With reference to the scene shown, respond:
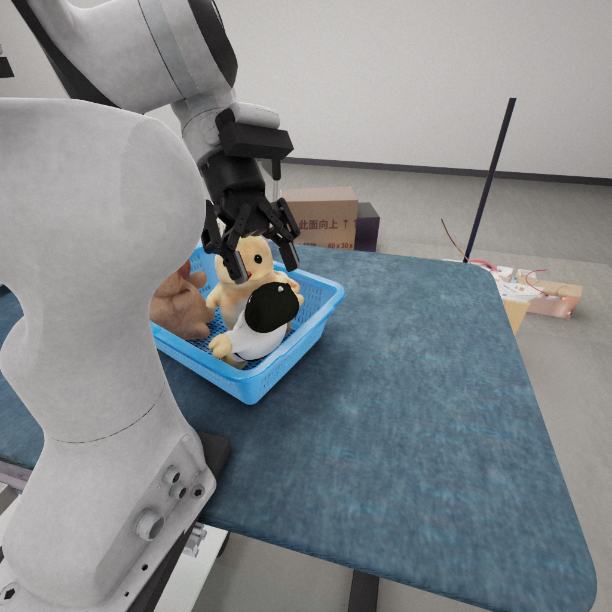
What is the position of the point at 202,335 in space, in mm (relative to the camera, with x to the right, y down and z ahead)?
(-177, 51, 592)

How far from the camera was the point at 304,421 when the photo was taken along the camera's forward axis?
1.627ft

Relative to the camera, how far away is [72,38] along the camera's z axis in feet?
1.027

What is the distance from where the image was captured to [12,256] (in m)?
0.185

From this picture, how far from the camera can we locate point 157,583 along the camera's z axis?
32.3 centimetres

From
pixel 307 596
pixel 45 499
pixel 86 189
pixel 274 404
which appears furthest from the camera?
pixel 307 596

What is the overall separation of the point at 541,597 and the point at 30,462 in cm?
60.4

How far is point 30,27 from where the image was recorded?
0.964 feet

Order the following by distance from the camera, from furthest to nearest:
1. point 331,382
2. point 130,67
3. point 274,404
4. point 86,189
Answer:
point 331,382 > point 274,404 > point 130,67 > point 86,189

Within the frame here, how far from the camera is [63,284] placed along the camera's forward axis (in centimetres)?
19.7

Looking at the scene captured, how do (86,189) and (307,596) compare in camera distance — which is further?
(307,596)

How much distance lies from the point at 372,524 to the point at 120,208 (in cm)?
40.1

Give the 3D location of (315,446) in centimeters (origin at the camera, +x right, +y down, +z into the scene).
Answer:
(1.3, 19.0, 46.4)

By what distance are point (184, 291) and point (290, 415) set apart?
10.04 inches

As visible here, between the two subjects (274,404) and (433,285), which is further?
(433,285)

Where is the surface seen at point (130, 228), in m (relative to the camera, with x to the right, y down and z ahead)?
(-0.091, -0.040, 0.179)

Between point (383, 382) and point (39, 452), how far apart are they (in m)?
0.494

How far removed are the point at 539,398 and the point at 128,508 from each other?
1.635m

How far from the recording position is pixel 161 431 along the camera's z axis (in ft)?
1.120

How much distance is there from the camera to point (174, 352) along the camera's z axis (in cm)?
55.5

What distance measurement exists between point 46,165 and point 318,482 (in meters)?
0.410

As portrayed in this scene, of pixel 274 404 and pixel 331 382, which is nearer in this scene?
pixel 274 404

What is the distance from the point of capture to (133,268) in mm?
197
